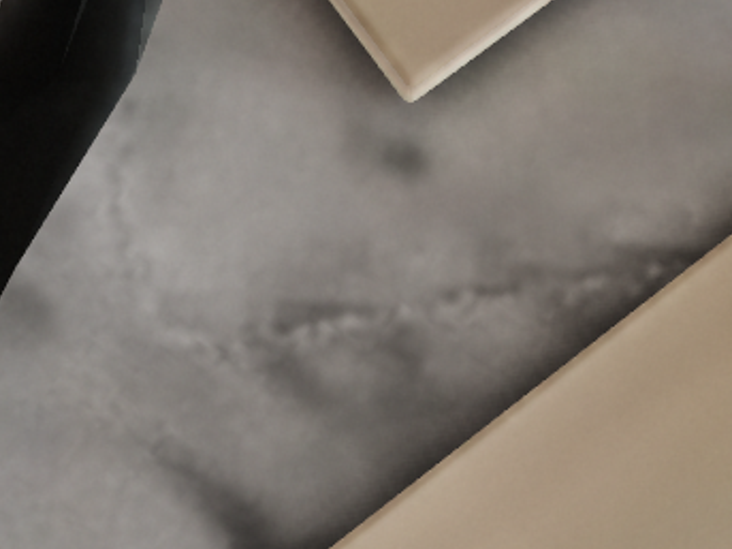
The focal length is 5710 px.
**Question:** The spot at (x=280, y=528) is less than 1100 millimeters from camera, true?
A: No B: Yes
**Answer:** B

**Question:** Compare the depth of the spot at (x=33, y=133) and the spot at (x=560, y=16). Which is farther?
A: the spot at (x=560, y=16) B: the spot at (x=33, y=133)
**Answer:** A

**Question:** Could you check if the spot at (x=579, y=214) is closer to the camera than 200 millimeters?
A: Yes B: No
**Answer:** B

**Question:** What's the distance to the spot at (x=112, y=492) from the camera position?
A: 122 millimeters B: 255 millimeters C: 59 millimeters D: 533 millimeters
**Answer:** D

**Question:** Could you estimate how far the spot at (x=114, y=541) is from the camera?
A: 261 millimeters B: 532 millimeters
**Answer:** B

